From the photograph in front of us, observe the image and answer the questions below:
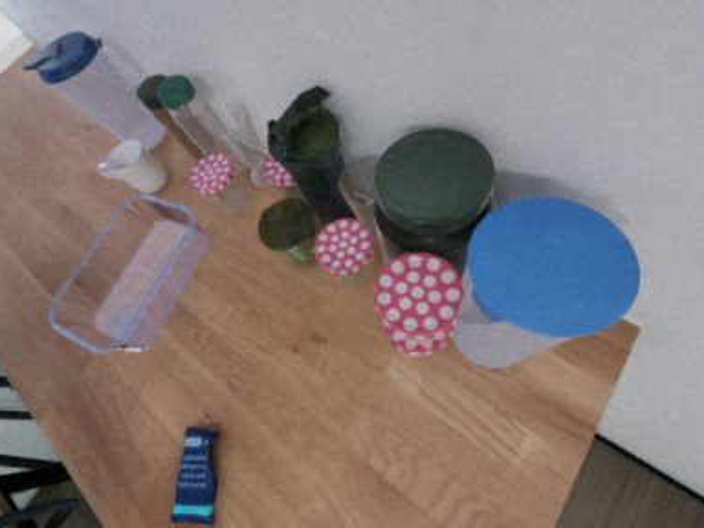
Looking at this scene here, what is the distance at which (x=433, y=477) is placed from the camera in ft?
1.333

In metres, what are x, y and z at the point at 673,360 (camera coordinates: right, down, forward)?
(0.448, 0.134, 0.459)

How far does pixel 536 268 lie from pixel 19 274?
98.9 centimetres

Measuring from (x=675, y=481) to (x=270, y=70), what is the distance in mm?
1507

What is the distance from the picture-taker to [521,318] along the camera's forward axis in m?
0.234

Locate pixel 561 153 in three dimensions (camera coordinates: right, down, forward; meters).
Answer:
(0.186, -0.098, 0.289)

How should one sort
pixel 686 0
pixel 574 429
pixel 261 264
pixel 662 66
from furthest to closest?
pixel 261 264
pixel 574 429
pixel 662 66
pixel 686 0

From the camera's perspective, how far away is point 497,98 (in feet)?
0.919

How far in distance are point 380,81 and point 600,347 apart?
0.430 metres

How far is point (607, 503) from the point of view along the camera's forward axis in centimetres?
105.4

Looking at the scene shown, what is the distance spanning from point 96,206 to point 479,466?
910mm

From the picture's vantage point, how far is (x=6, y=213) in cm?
79.3

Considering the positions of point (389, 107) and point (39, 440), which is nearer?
point (389, 107)

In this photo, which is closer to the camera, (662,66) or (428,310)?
(662,66)

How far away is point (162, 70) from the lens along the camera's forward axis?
65.6cm

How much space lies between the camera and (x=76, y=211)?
0.742 m

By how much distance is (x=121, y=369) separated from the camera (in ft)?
1.816
